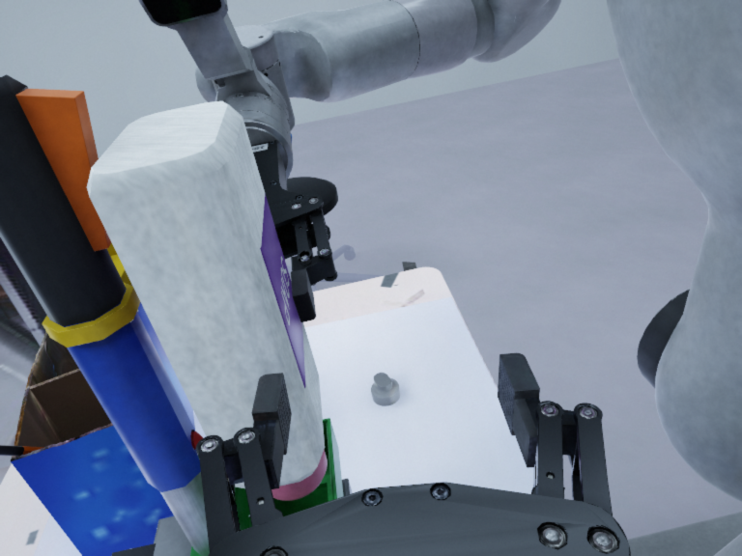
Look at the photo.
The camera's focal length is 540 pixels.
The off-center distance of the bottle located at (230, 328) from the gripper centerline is 57 millimeters to the left.
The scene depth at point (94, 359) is 226 millimeters.
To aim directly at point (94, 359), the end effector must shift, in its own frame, down.
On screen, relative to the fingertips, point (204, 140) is higher.
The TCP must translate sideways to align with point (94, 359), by 121 millimeters to the left.
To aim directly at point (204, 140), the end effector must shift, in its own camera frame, up.
